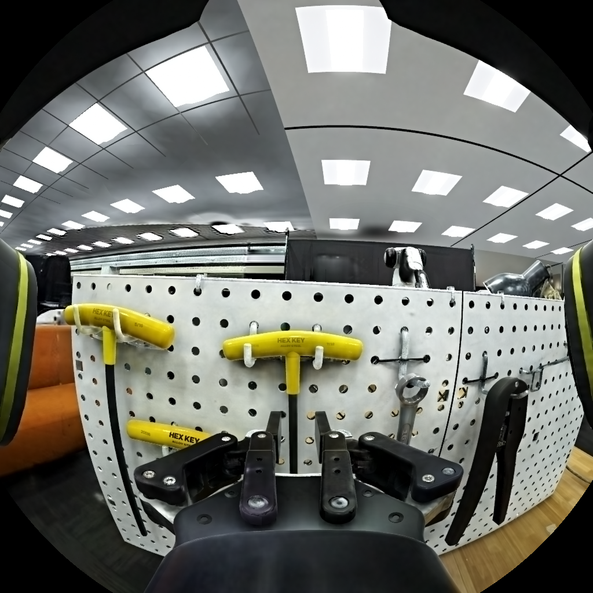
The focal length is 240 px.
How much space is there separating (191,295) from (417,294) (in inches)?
7.64

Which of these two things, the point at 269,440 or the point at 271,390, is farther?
the point at 271,390

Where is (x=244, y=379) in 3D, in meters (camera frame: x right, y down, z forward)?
(-0.043, 0.069, 0.188)

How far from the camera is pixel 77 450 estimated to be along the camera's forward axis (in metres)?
0.845

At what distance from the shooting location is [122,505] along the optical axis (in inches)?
6.59

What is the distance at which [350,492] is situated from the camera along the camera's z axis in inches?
2.35

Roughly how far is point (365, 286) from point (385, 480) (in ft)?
0.472

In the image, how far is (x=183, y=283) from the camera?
0.628ft

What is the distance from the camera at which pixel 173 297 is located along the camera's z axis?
0.625 ft

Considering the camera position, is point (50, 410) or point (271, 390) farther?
point (50, 410)

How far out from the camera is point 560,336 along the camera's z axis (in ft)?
0.619

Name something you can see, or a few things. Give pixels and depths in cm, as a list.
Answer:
- silver wrench (405, 428): 15.6 cm
- black pliers (507, 413): 13.9 cm

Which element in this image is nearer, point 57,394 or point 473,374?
point 473,374

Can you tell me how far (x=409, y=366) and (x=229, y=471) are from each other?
0.164m

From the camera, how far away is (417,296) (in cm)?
19.1

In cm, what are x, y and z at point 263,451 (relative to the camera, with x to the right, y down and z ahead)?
(-1.4, 6.7, 8.8)

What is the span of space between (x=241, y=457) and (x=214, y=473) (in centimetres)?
1.8

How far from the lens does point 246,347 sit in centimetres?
16.3
